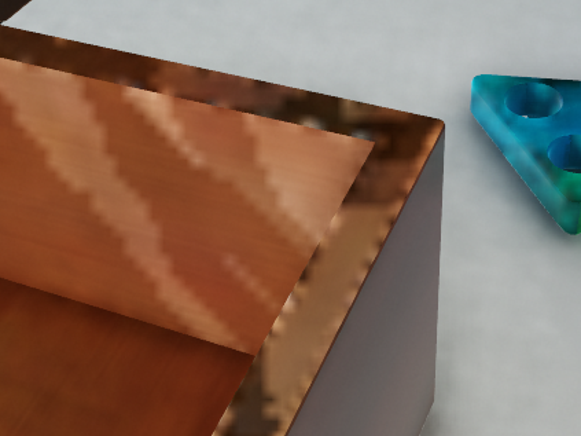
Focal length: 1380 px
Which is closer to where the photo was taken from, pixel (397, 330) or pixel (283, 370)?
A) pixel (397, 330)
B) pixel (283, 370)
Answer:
B
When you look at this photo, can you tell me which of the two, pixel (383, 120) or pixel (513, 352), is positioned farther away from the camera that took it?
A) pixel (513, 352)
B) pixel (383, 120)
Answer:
A
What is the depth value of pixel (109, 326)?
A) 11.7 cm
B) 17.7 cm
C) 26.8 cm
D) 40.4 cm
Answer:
C
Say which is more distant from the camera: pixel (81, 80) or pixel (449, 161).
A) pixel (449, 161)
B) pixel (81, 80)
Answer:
A
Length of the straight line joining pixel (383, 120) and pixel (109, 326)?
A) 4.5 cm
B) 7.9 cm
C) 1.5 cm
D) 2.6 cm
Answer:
B
